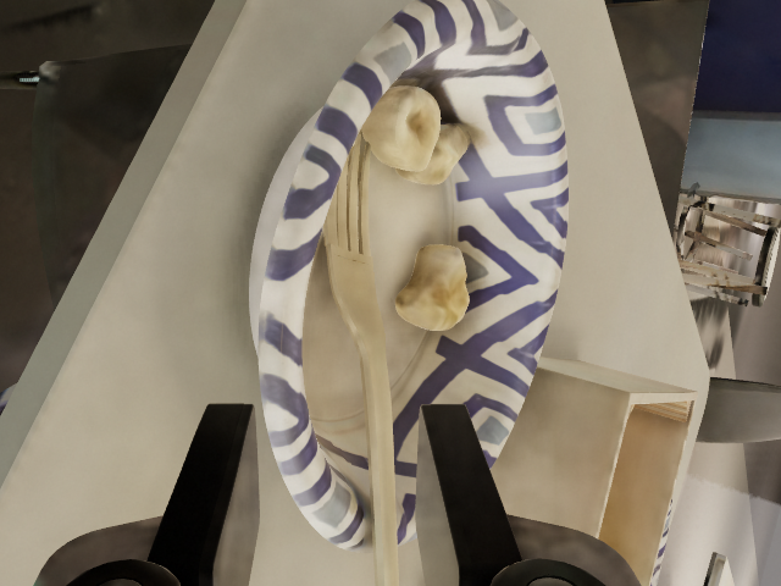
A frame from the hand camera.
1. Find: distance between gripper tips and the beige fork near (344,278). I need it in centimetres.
8.6 centimetres
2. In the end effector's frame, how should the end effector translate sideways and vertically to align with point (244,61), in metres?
left: 0.021 metres, up: 0.058 metres
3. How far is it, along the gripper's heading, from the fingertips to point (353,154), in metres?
0.106 metres
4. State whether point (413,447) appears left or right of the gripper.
right
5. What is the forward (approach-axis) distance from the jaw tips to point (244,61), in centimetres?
7.9 centimetres
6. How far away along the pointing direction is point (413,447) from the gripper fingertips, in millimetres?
105 millimetres
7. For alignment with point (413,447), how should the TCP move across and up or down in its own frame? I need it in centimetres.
right: 2.4 centimetres, down: 5.8 centimetres
